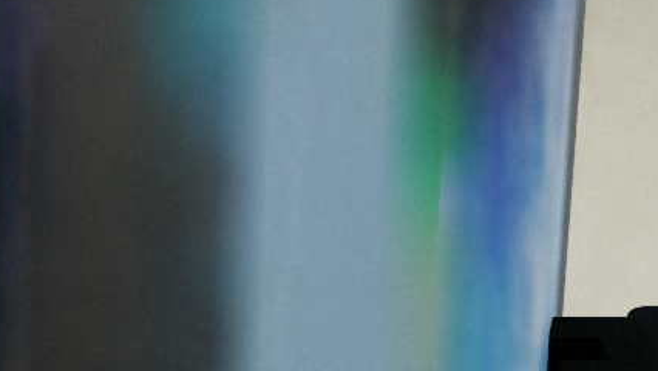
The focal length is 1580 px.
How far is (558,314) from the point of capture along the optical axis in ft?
0.23

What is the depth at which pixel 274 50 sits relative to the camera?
0.176 feet

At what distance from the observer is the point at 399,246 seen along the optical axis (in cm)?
5.3

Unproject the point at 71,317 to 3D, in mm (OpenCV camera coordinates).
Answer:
(-9, 5, 56)

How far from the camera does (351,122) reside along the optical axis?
0.05 m

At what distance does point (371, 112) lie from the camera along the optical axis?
5.3 centimetres

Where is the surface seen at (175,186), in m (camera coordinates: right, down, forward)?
(-0.005, 0.000, 0.055)

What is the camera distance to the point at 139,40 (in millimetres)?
55

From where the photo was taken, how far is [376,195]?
0.05 meters

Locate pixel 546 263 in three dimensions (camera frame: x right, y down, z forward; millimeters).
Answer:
(8, 3, 60)

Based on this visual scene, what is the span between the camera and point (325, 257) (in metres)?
0.05

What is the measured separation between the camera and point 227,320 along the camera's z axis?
0.181ft
